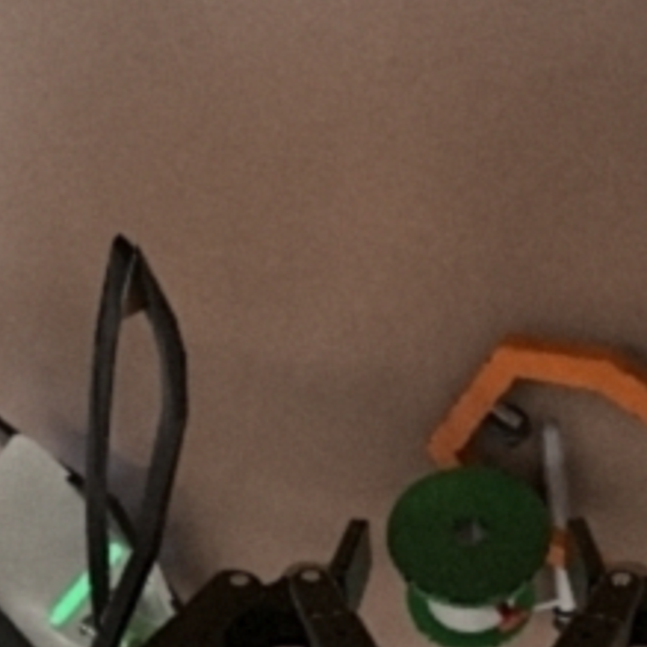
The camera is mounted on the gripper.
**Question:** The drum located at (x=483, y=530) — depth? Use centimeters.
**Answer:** 17.7

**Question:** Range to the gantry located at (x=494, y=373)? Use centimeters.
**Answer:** 17.1

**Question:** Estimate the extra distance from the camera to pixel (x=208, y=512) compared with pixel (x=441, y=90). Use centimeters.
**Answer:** 20.6

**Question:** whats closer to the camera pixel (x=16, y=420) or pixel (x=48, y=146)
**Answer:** pixel (x=48, y=146)

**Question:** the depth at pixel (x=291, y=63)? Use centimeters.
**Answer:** 16.7

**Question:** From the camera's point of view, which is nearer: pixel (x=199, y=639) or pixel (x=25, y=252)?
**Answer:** pixel (x=199, y=639)

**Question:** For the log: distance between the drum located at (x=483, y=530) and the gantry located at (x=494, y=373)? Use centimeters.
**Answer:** 5.8

